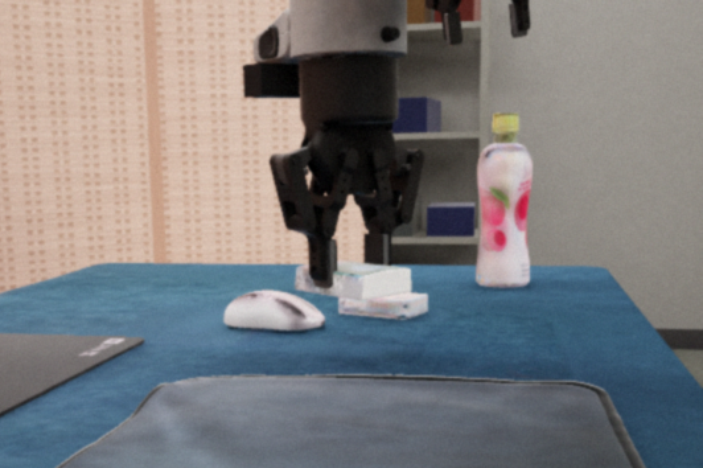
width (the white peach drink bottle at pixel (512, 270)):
0.054 metres
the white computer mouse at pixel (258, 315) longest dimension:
0.088 metres
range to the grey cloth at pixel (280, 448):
0.520 metres
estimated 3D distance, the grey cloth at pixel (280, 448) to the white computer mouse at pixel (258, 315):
0.385 metres
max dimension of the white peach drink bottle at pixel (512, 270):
0.184 metres
